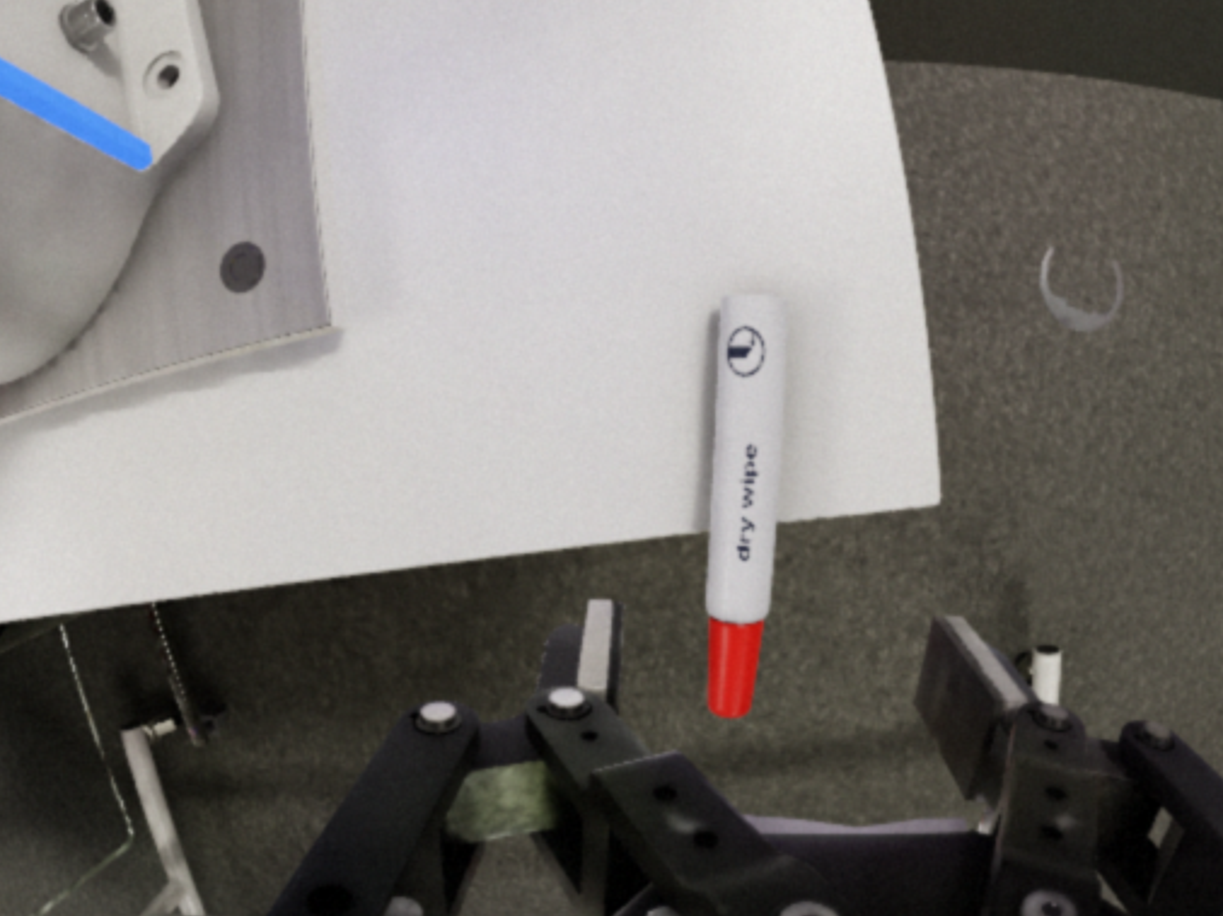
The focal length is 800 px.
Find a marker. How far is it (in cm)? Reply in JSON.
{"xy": [752, 361], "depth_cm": 20.5}
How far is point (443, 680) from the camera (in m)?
1.055
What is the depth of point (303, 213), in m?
0.205
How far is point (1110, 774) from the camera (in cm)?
10.9
